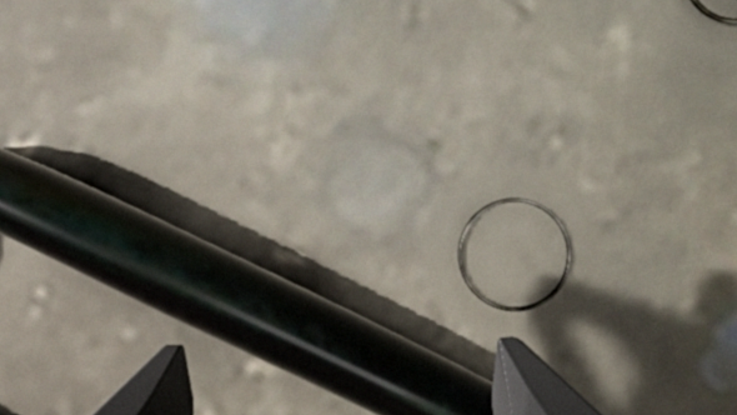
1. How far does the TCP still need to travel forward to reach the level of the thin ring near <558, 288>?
About 100 mm, forward only.
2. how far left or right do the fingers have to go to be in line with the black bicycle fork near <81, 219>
70 mm to the left.
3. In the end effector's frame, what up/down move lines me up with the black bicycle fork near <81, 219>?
The gripper's vertical error to the black bicycle fork near <81, 219>, expressed in its own frame, is 25 mm down.
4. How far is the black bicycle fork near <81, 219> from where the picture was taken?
It's about 192 mm away.
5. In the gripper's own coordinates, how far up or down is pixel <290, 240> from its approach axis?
The gripper's vertical error to pixel <290, 240>, expressed in its own frame, is 53 mm down.
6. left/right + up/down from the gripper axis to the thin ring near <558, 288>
Shift 73 mm to the right and 65 mm down.
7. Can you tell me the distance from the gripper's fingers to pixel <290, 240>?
About 122 mm from pixel <290, 240>.
